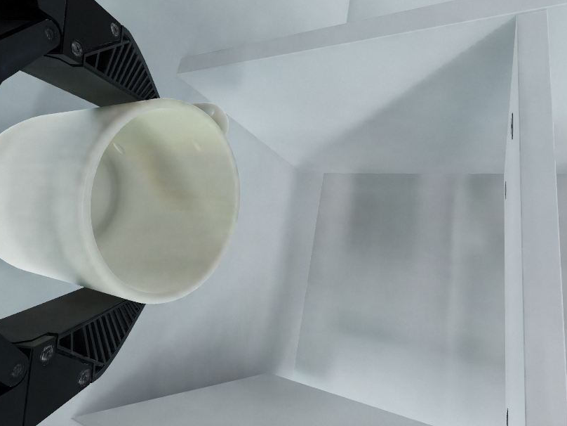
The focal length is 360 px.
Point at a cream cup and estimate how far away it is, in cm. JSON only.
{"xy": [95, 206], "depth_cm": 21.0}
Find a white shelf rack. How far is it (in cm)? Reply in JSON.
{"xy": [474, 109], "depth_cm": 27.7}
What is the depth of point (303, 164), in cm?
46.6
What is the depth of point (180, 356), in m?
0.308
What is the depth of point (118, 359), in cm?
25.7
